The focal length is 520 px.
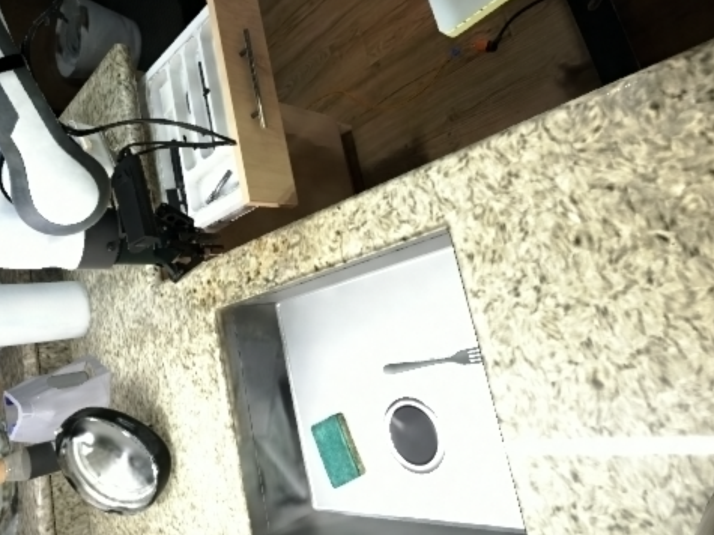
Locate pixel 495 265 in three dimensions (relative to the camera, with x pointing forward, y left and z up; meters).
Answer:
(0.555, -0.142, 0.003)

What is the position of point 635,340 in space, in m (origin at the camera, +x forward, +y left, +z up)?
(0.475, -0.239, -0.063)

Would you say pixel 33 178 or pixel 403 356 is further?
pixel 403 356

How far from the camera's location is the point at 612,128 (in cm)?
48.0

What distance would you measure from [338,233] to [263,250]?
0.160m

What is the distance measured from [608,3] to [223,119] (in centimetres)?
88.3

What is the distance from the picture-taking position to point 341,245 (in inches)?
27.25

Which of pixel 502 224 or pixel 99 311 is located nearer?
pixel 502 224

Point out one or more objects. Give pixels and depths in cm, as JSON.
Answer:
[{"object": "wooden drawer", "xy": [262, 169], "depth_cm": 92.0}, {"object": "lidded pan", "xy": [116, 447], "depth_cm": 102.3}]

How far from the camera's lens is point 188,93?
3.473ft

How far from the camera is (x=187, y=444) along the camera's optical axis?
958 mm

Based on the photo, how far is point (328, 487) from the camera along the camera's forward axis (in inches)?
36.51

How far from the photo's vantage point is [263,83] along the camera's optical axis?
980mm

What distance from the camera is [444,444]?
77.2 centimetres

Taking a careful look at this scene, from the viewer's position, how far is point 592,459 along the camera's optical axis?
0.501 m

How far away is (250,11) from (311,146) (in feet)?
1.936

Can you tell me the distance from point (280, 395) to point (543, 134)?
2.145ft

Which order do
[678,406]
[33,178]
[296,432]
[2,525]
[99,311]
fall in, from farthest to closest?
1. [2,525]
2. [99,311]
3. [296,432]
4. [33,178]
5. [678,406]
